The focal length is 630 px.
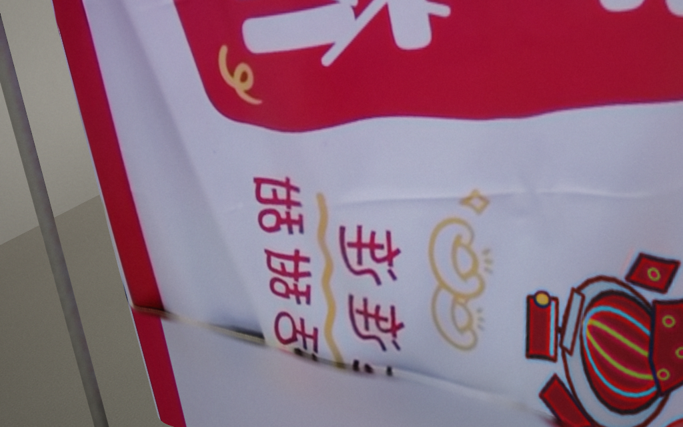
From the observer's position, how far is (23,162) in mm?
807

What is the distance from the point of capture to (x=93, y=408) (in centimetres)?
94.8

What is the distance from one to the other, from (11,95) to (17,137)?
5.3 centimetres

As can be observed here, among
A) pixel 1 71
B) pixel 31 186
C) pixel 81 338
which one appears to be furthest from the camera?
pixel 81 338

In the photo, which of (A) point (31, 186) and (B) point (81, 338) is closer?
(A) point (31, 186)

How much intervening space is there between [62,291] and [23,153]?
0.652 ft

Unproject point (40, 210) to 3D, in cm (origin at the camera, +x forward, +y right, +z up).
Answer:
(83.0, -39.5, 0.4)

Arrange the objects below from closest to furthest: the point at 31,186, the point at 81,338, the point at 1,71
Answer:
the point at 1,71 → the point at 31,186 → the point at 81,338

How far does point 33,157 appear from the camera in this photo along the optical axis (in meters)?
0.807

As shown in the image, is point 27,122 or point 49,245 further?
point 49,245

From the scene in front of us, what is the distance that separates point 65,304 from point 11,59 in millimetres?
334

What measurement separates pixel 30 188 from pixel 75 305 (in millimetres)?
180

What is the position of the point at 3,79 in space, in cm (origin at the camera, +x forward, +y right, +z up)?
(76.6, -40.9, 16.3)

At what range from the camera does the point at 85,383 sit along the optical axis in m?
0.931

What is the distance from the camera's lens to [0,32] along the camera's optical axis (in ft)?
2.461

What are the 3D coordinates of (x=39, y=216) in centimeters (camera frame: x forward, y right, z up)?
(83.3, -39.9, -0.4)

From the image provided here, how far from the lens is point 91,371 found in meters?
0.929

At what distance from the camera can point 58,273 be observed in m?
0.864

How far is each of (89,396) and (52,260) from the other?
22.5 cm

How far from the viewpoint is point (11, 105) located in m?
0.778

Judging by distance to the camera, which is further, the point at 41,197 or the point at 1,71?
the point at 41,197

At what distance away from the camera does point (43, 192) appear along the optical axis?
0.825m

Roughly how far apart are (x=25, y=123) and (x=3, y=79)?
5.7cm
